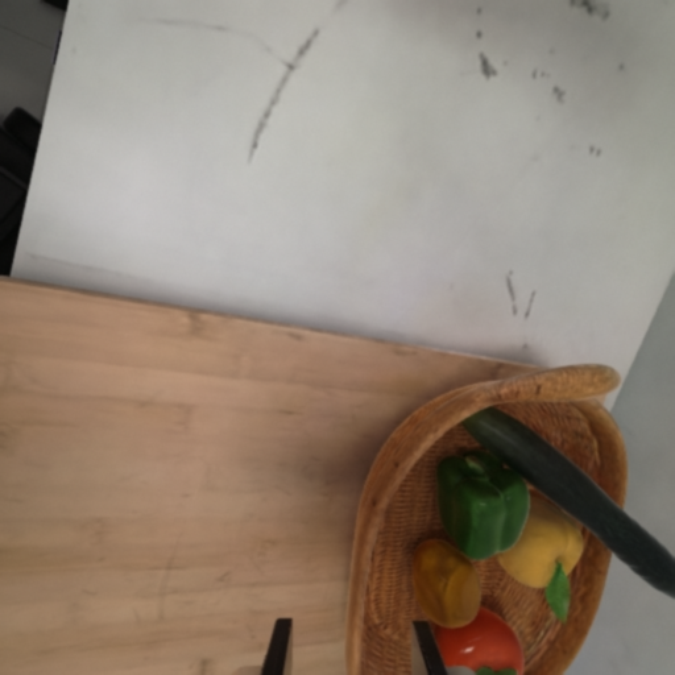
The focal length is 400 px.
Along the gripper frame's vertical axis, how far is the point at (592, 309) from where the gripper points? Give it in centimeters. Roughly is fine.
19 centimetres up.
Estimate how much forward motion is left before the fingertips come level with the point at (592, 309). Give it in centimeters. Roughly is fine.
24 centimetres.
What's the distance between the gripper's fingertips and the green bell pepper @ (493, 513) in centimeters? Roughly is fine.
19 centimetres.
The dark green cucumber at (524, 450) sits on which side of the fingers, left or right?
Right.
